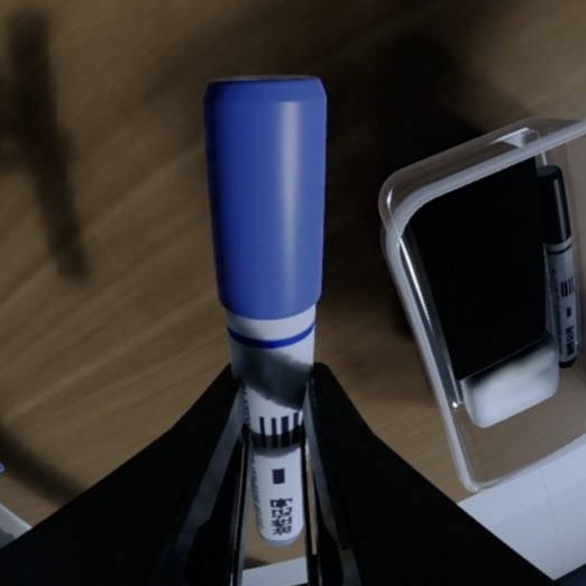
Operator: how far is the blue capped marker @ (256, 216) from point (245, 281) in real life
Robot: 1.2cm.
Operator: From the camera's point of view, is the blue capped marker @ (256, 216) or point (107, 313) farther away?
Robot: Point (107, 313).
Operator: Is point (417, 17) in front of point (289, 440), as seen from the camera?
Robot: No.
